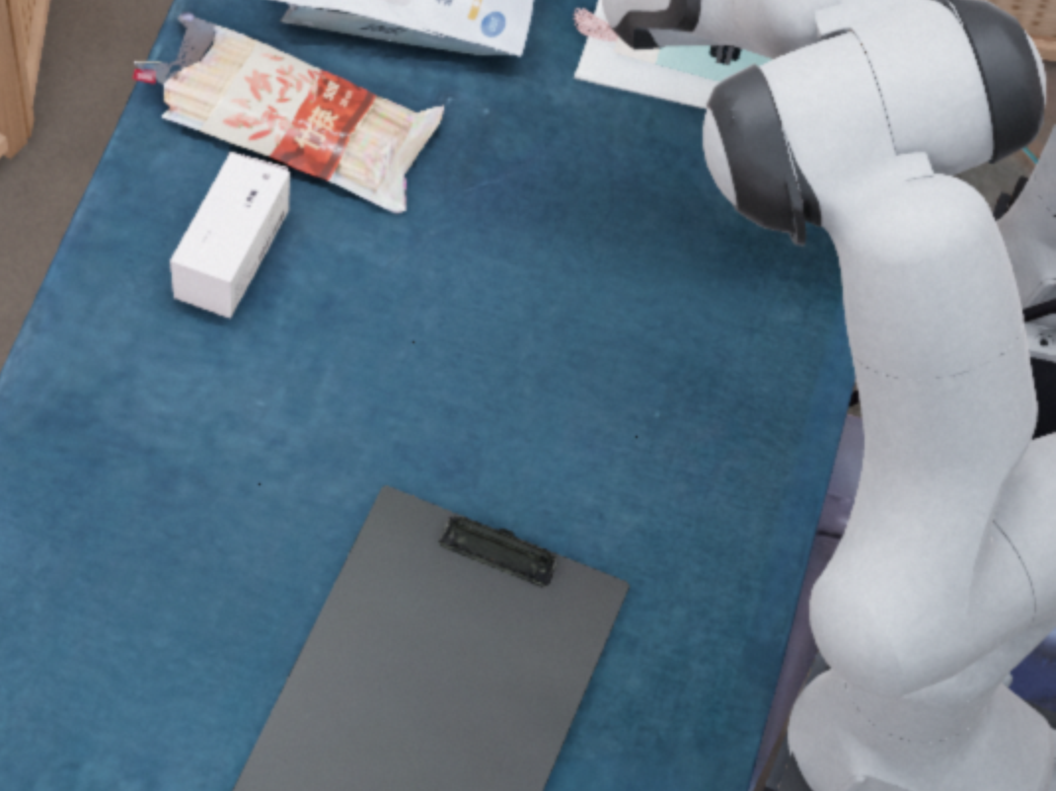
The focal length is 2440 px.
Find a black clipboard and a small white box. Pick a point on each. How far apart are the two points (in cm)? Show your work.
Black clipboard: pixel (462, 636), depth ≈ 201.0 cm
Small white box: pixel (247, 194), depth ≈ 216.2 cm
Difference across the image ≈ 41.6 cm
Depth difference = 216.2 - 201.0 = 15.2 cm
Straight-line distance = √(difference across the image² + depth difference²) = √(41.6² + 15.2²) = 44.3 cm
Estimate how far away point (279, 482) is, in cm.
208.6
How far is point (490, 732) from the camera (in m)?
1.967
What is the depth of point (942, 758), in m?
1.835
